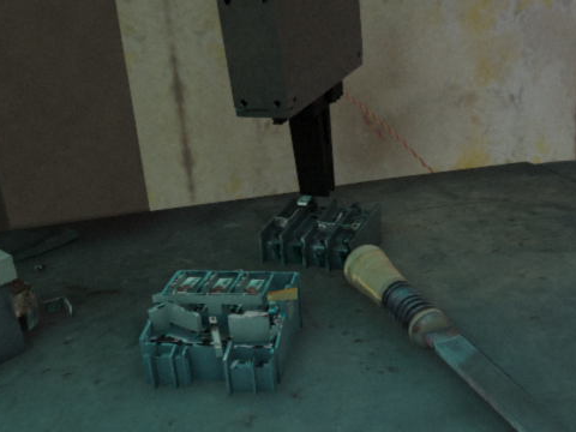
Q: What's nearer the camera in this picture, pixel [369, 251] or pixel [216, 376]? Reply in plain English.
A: Between pixel [369, 251] and pixel [216, 376], the lens is nearest to pixel [216, 376].
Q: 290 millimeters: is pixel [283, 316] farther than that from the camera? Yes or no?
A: Yes
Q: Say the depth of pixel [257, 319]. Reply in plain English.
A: The camera is separated from pixel [257, 319] by 356 millimeters.
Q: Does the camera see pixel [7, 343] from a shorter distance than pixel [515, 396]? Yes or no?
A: No
